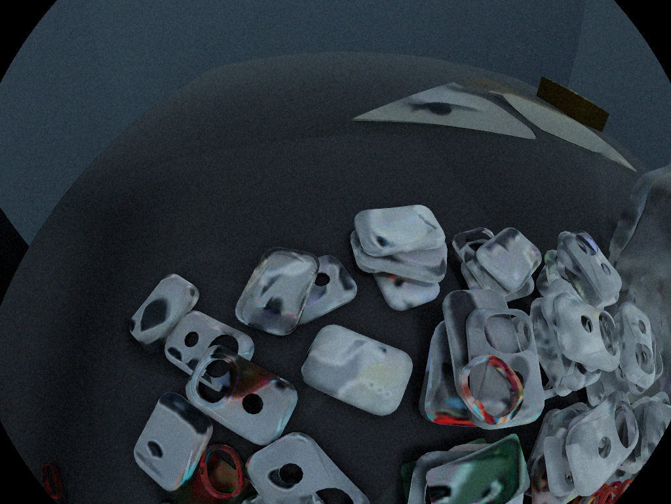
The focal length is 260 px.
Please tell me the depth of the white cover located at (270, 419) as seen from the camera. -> 9.7 centimetres
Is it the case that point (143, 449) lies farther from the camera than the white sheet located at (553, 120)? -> nope
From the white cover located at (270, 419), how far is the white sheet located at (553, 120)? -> 86.2 centimetres
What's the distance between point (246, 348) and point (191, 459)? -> 6.8 centimetres
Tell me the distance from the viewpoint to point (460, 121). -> 34.4 centimetres
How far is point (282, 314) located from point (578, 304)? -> 15.4 centimetres
